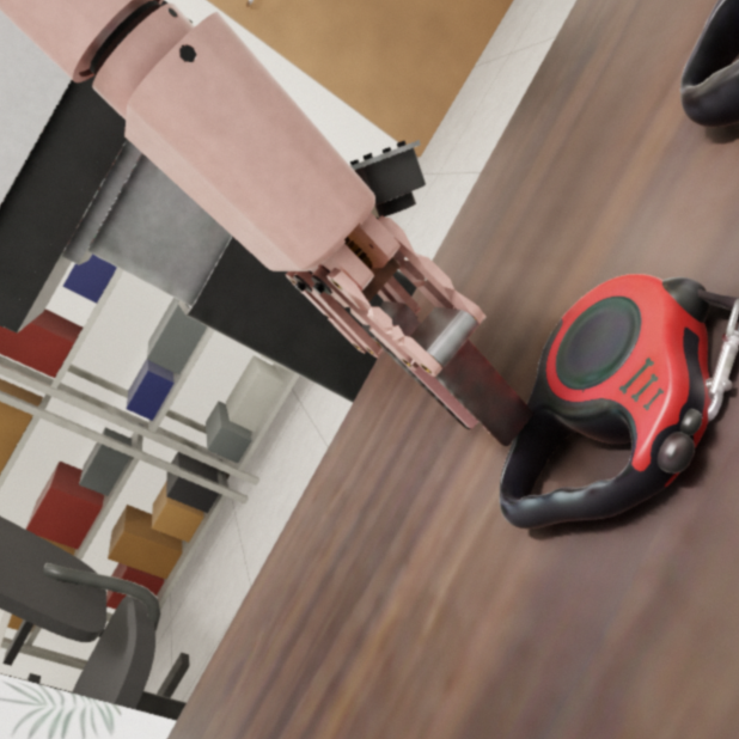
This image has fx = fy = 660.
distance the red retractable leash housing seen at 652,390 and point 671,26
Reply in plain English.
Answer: About 29.9 cm apart.
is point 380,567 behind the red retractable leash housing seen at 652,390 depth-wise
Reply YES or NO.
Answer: YES.
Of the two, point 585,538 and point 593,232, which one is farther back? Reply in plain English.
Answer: Point 593,232 is the more distant one.
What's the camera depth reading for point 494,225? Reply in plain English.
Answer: Roughly 50.8 cm.
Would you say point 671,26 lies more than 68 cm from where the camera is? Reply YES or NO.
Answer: NO.
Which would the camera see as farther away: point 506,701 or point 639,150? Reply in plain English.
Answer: Point 639,150 is farther.
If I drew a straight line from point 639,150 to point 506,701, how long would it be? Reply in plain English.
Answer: 31.3 cm
